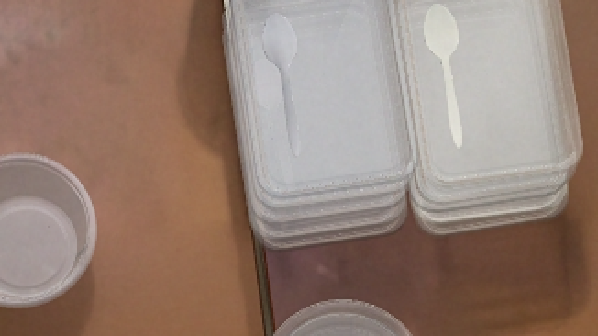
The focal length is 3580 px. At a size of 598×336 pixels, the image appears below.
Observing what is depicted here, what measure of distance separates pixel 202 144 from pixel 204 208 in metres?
0.051

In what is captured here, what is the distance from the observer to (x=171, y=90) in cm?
278.4

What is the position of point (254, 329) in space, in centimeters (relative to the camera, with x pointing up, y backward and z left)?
(-12.3, -274.0, 3.4)

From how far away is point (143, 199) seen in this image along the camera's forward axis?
2765 mm

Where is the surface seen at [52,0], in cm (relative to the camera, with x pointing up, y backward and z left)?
(13.1, -280.3, 19.3)

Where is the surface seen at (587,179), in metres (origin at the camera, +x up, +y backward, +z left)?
(-0.008, -2.761, -0.222)

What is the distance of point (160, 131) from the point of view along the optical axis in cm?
277.7

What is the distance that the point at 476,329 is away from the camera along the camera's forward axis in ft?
8.975

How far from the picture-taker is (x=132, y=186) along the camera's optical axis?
2.767 metres

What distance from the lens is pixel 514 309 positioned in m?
2.739

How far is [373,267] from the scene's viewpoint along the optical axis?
2748 mm

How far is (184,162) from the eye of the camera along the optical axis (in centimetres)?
277.1

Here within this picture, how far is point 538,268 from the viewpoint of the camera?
274.6 centimetres
